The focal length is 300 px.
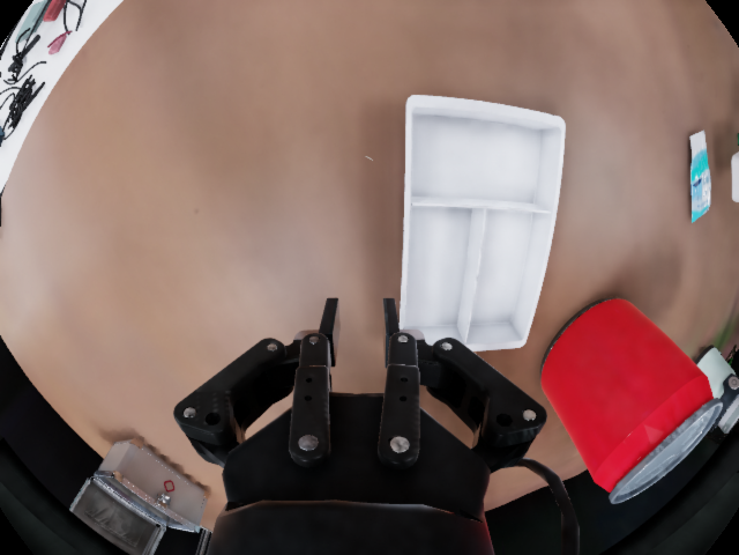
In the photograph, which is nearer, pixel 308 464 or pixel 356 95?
pixel 308 464

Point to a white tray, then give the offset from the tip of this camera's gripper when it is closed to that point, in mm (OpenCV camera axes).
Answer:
[478,286], offset (119, -11, 125)

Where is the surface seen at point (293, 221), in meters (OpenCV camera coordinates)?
(-0.071, -0.053, 0.273)

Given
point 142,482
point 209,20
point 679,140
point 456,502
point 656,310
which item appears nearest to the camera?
point 456,502

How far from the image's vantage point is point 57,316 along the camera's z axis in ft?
1.08

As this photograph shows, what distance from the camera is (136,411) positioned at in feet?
1.37

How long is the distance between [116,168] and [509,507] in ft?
3.36

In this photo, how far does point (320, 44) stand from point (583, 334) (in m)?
0.41

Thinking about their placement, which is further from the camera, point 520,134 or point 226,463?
point 520,134

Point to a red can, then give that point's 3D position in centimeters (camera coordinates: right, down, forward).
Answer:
(650,406), at (25.8, 11.8, 17.0)

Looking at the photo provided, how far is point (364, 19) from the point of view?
0.635 ft

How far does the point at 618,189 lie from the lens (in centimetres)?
25.1

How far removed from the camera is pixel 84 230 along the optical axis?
0.880ft

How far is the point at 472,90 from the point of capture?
22.1cm

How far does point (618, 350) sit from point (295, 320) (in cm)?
35.9

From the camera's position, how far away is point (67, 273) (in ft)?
0.96

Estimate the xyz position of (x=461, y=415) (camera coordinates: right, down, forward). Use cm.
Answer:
(3.9, 5.9, 11.5)

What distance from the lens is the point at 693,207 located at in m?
0.24

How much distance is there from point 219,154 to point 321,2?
0.17 metres
